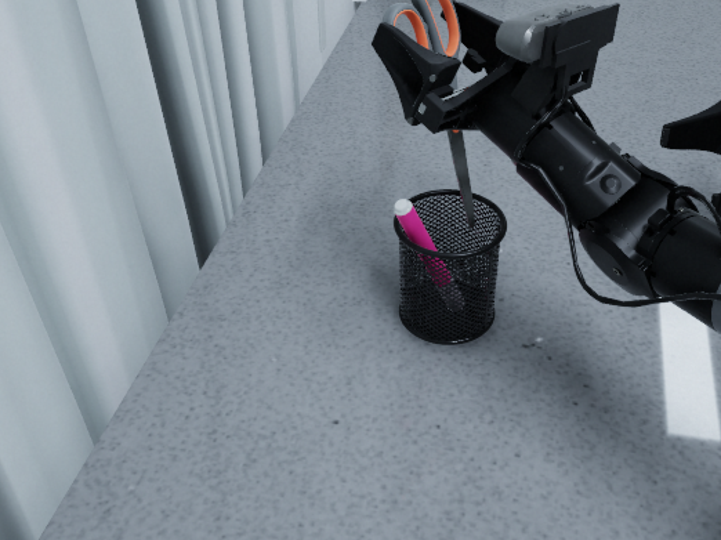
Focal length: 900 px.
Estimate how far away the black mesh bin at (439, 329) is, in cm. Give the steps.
Actual size ≈ 13.2 cm
Opposite edges: (450, 189), (450, 345)
Size in pixels = 345 - 189 = 156 px
Depth = focal length × actual size / size in pixels = 900 × 13.2 / 156 = 76.2 cm
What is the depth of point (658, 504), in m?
0.62
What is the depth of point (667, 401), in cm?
70.5
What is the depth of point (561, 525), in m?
0.61
